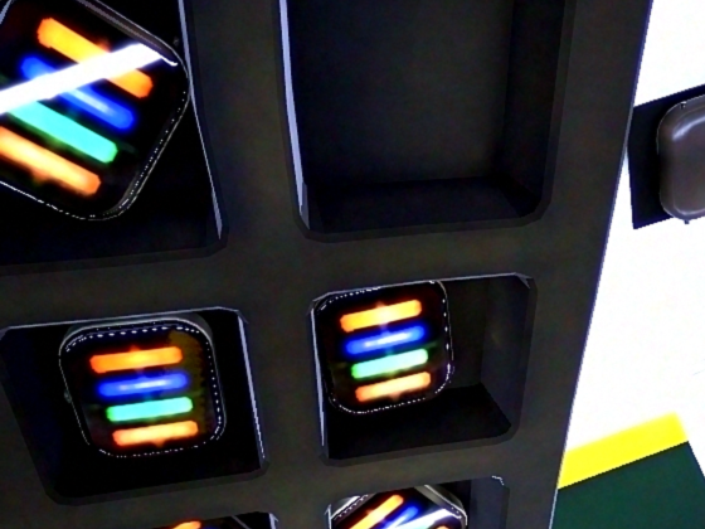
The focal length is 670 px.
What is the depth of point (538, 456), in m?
0.220
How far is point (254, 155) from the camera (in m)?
0.149
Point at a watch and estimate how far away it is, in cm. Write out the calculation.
Pixel: (157, 396)
Opposite edges: (64, 395), (220, 376)
Apparent size = √((220 - 64)² + (395 - 376)²) = 157 px
True size ≈ 4.4 cm
Distance = focal length × true size / apparent size = 670 × 4.4 / 157 = 18.8 cm
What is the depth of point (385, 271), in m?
0.172
